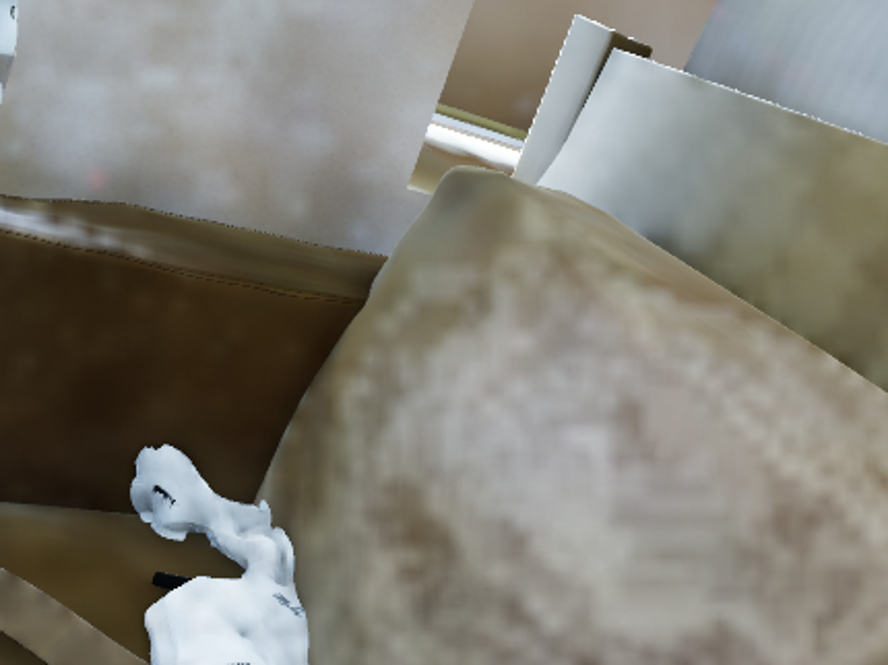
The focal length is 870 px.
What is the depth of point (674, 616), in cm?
46.2
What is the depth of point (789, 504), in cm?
45.1
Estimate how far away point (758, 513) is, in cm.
46.1
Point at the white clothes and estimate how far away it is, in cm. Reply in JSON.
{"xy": [199, 618], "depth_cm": 67.1}
